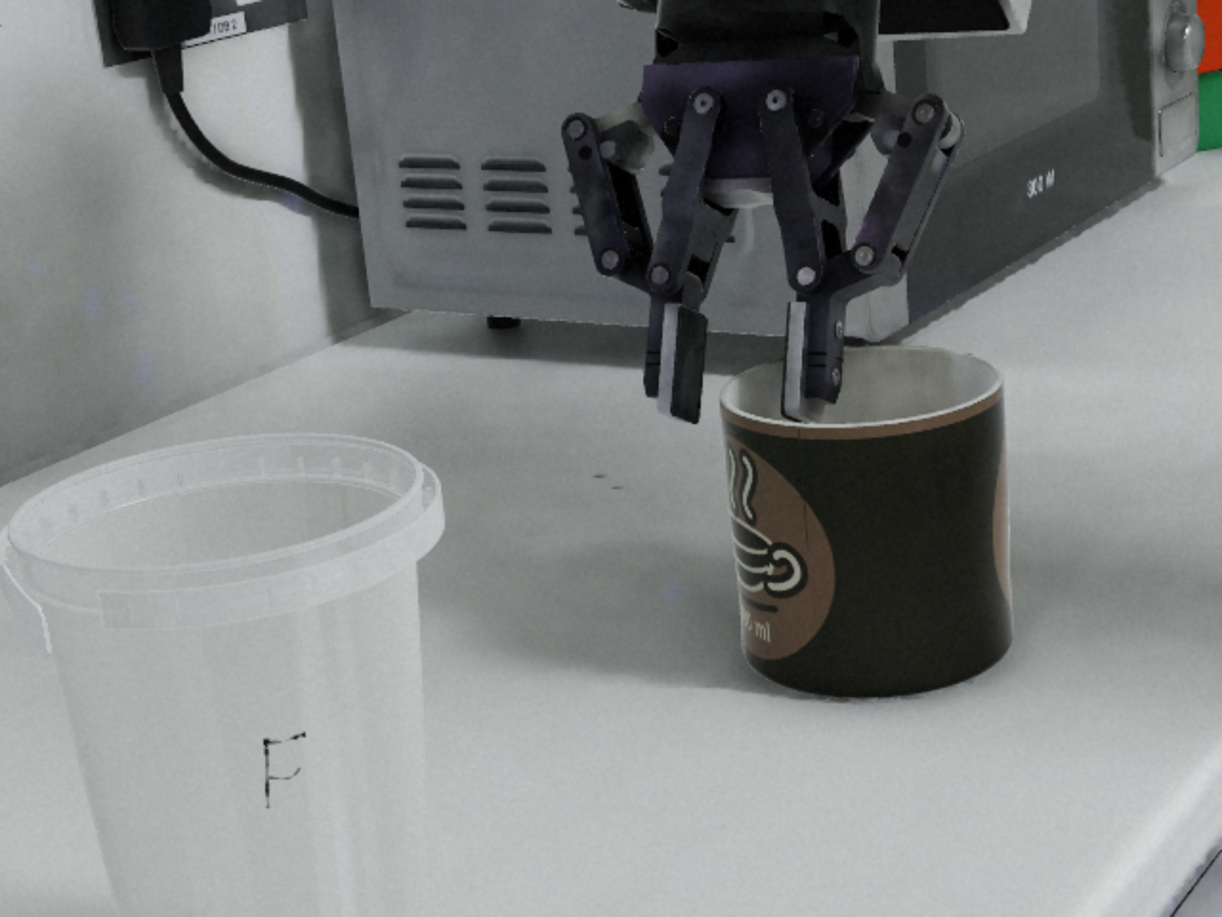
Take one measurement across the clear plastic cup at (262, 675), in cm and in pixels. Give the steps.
Physical size ≈ 8.4 cm
Opposite edges: (55, 675), (421, 675)
Size in the image = 421 − 55 = 366 px
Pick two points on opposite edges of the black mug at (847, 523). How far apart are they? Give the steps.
Physical size ≈ 8.7 cm
Opposite edges: (731, 529), (1009, 515)
Size in the image = √((1009 − 731)² + (529 − 515)²) = 278 px
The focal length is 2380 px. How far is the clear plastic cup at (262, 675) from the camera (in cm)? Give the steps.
Distance = focal length × physical size / size in the image = 2380 × 8.4 / 366 = 54.6 cm
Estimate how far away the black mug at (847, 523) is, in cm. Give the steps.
Distance = focal length × physical size / size in the image = 2380 × 8.7 / 278 = 74.5 cm
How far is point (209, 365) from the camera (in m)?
1.16
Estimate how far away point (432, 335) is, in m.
1.23
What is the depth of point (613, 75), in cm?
108.6
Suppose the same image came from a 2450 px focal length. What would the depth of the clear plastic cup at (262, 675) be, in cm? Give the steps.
Distance = focal length × physical size / size in the image = 2450 × 8.4 / 366 = 56.2 cm
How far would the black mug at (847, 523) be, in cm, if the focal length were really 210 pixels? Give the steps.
Distance = focal length × physical size / size in the image = 210 × 8.7 / 278 = 6.6 cm
